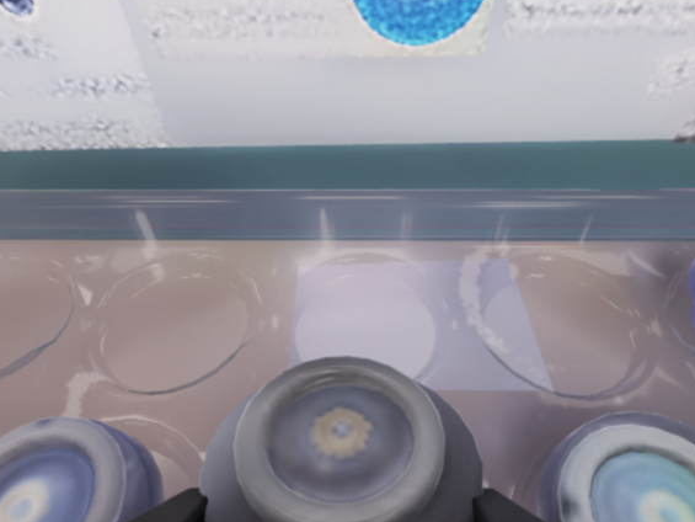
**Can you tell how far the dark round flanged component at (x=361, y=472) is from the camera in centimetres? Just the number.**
6.0

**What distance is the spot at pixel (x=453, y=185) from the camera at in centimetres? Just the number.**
19.8

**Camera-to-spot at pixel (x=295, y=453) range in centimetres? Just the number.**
6.3

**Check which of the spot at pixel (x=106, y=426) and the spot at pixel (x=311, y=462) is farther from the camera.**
spot at pixel (x=106, y=426)

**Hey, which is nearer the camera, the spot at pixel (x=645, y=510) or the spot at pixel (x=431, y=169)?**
spot at pixel (x=645, y=510)

